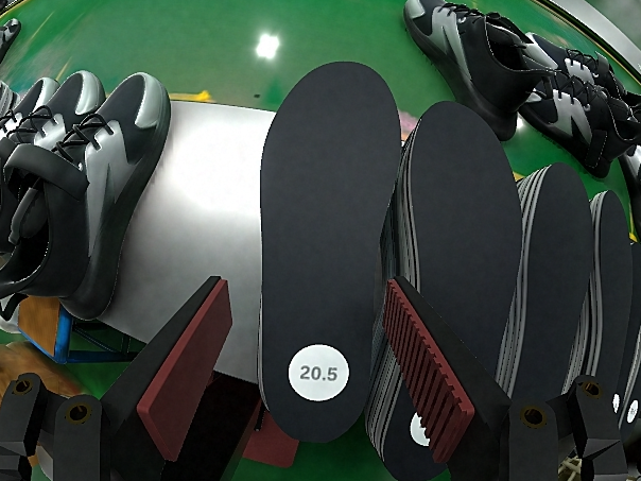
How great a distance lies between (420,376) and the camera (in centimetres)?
7.1

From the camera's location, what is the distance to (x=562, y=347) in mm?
147

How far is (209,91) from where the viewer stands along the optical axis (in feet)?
0.922

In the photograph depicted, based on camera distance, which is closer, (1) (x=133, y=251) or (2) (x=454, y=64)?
(1) (x=133, y=251)

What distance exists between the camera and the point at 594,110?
214mm

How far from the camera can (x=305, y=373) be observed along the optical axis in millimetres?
130

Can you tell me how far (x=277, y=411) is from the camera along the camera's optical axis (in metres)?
0.126

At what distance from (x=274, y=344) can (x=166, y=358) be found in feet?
0.249

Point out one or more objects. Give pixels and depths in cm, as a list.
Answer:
- black insole (311, 368): 13.0 cm
- black grey sneaker (491, 64): 21.6 cm

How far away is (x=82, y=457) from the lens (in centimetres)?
2.5

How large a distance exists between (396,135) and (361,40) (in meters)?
0.243

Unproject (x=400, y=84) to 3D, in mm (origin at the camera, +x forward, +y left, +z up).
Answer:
(290, -94, 179)

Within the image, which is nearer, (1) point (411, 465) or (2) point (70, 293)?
(1) point (411, 465)

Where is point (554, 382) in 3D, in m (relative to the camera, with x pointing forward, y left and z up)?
(0.143, -0.171, -0.103)

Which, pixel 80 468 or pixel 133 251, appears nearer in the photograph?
pixel 80 468

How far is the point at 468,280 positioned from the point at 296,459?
41.00 inches

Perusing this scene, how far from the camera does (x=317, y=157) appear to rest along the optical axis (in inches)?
5.88

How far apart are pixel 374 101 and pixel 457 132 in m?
0.054
